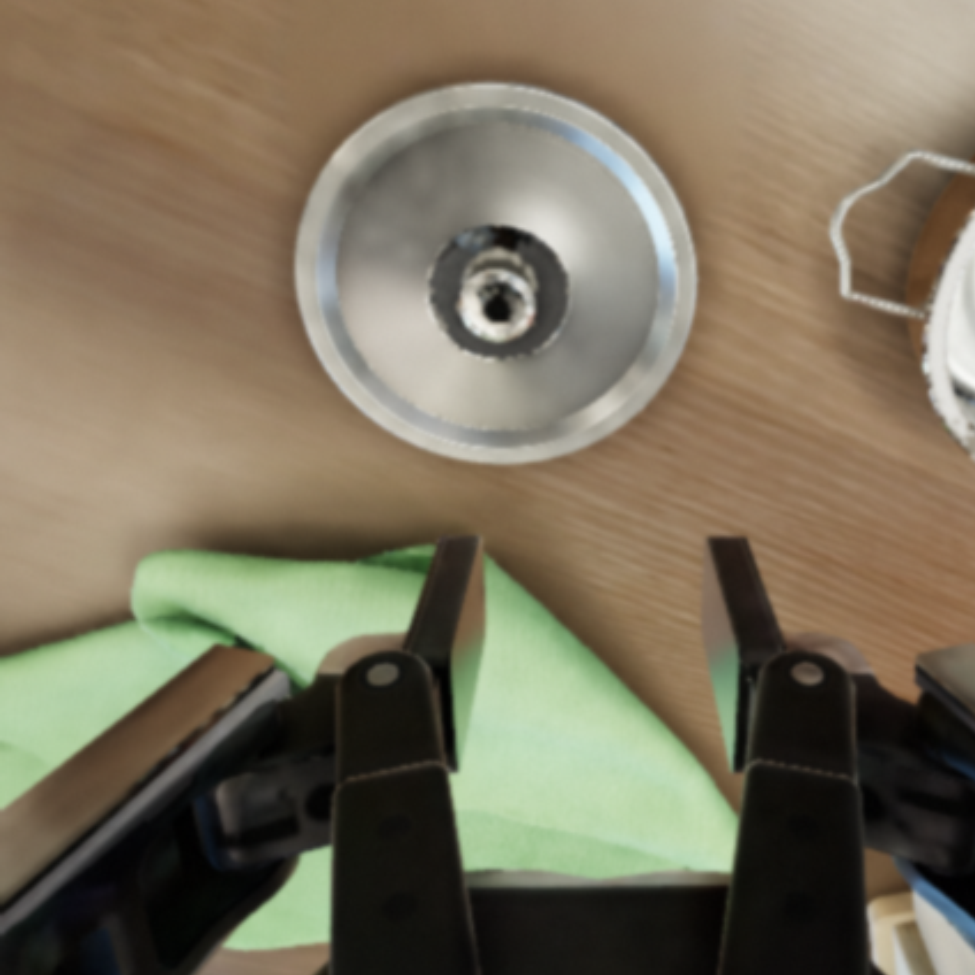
<question>the silver pot lid relative to the jaws, all three axes please</question>
<answer>Left: 13 mm, up: 48 mm, forward: 70 mm</answer>
<question>gap between jaw tips and the spot at pixel (939,341)?</question>
<answer>Roughly 97 mm</answer>
<question>Across and up/down, how far is the spot at pixel (277,592) from where the TCP is pointing?</question>
<answer>Left: 84 mm, down: 41 mm</answer>
<question>Is the spot at pixel (277,592) still farther away than 36 mm along the line the tool tip is pointing? Reply YES or NO.</question>
<answer>YES</answer>
